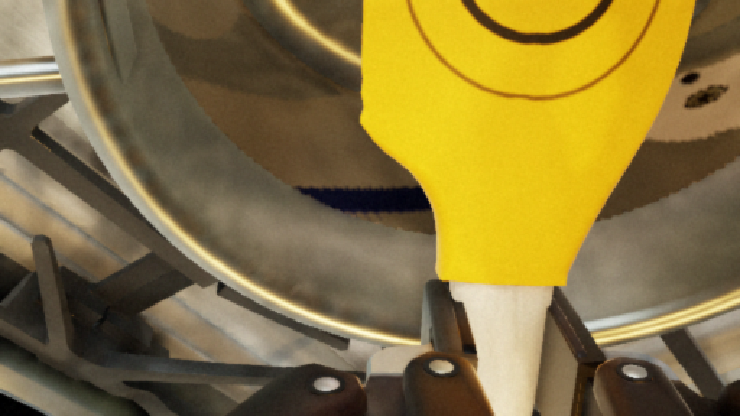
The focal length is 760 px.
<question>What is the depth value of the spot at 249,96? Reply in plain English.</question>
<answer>Somewhere near 0.206 m.</answer>
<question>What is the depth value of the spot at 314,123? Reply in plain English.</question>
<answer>Somewhere near 0.224 m.</answer>
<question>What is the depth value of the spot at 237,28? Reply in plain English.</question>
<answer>Somewhere near 0.216 m.</answer>
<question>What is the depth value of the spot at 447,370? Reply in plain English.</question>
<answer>Somewhere near 0.120 m.</answer>
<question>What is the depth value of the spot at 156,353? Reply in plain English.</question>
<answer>Somewhere near 0.416 m.</answer>
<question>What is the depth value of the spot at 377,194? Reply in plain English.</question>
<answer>Somewhere near 0.218 m.</answer>
